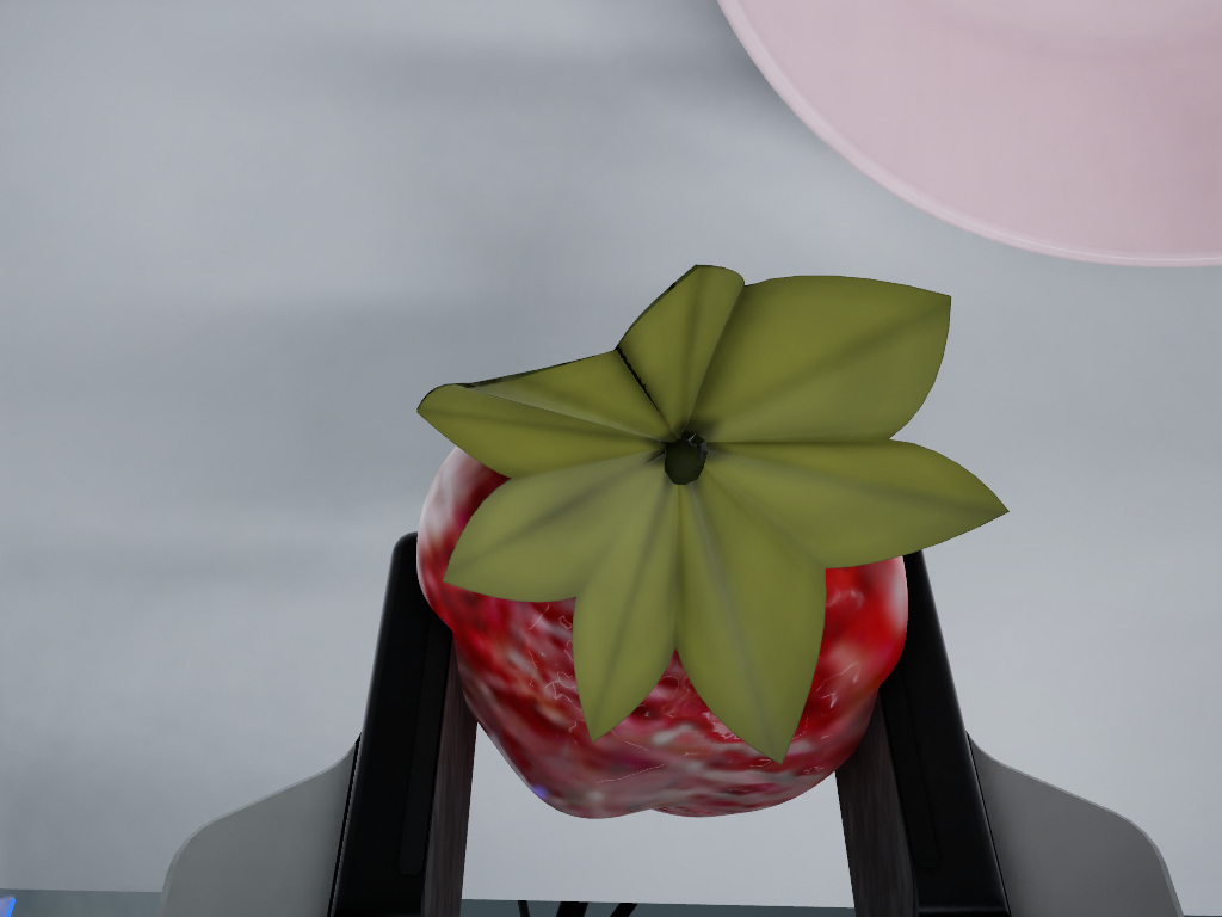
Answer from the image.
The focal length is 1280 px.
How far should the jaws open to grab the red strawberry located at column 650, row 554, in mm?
42
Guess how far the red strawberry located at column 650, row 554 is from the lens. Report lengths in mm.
87
